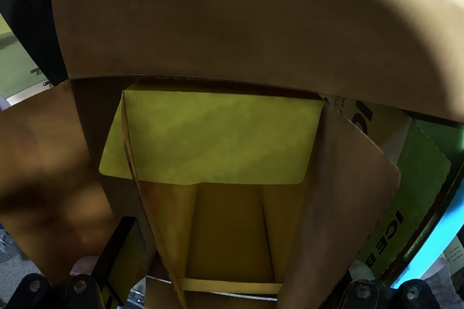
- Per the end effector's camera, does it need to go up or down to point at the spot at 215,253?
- Down
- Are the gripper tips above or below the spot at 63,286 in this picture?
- Above
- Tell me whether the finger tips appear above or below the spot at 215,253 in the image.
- Above
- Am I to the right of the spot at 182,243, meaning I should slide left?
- Yes
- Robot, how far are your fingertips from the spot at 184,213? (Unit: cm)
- 6.3 cm
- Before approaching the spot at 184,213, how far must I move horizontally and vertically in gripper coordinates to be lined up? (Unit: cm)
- 3.0 cm left, 3.4 cm down
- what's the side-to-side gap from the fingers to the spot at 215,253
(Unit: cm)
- 0.8 cm left
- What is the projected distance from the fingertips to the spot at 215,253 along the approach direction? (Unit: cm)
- 3.5 cm
